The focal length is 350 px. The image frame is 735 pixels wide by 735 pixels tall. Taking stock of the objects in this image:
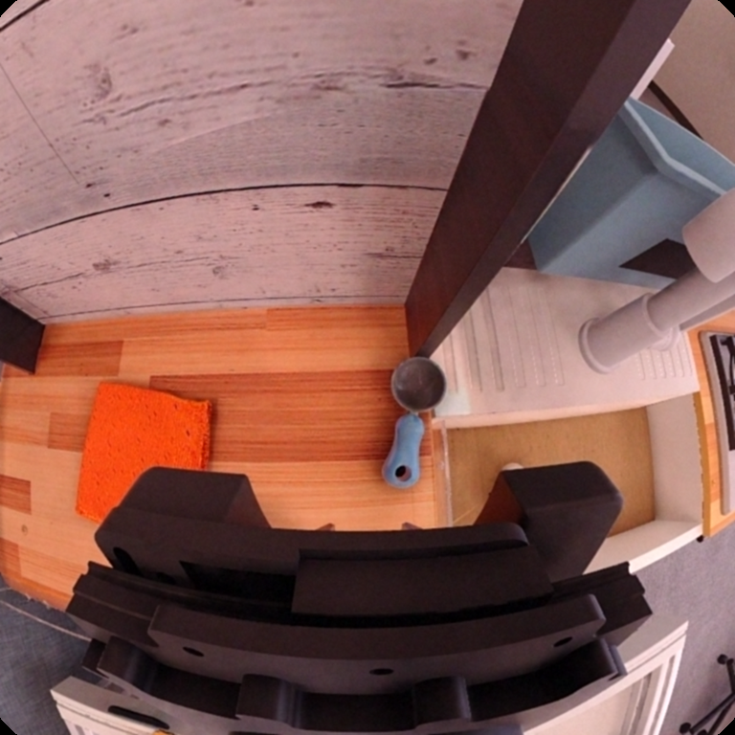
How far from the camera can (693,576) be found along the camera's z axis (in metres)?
0.68

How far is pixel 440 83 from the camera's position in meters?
0.09

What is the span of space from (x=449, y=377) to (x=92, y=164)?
239 mm

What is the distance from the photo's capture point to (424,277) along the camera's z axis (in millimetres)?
191

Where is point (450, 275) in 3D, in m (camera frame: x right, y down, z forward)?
(0.036, -0.040, 0.147)

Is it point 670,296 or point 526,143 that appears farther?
point 670,296

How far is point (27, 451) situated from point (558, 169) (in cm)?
37.8

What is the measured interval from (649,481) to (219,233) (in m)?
0.50

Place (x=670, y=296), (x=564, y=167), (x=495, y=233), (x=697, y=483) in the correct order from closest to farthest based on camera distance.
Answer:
(x=564, y=167), (x=495, y=233), (x=670, y=296), (x=697, y=483)

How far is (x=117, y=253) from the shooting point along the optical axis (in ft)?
0.51

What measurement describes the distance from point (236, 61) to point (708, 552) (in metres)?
1.62

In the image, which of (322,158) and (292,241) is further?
(292,241)

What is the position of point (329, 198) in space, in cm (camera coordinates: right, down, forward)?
(-1.7, -7.4, 14.0)

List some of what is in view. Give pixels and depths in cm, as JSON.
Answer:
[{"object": "tap spout", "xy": [710, 226], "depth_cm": 7.5}]

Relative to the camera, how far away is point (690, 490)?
257mm

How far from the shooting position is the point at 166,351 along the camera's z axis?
0.23m

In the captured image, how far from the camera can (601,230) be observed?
148mm

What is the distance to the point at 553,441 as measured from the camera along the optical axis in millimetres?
333
